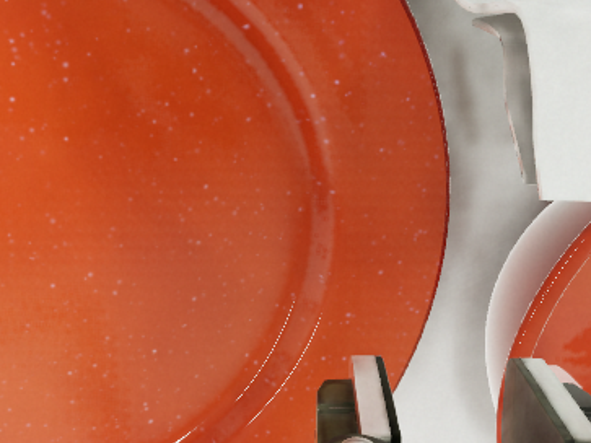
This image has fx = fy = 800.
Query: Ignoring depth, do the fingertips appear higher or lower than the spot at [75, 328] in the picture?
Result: Lower
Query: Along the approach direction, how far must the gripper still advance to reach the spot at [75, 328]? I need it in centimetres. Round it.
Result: Roughly 8 centimetres
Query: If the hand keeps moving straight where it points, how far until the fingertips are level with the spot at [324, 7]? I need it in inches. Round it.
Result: Roughly 3 inches
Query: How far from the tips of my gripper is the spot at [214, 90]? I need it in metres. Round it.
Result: Roughly 0.11 metres
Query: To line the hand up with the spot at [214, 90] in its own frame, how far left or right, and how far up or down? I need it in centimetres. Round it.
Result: Left by 5 centimetres, up by 6 centimetres
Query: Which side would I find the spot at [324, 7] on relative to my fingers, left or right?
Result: Left
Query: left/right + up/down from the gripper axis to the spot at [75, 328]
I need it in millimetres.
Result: Left by 98 millimetres, down by 15 millimetres
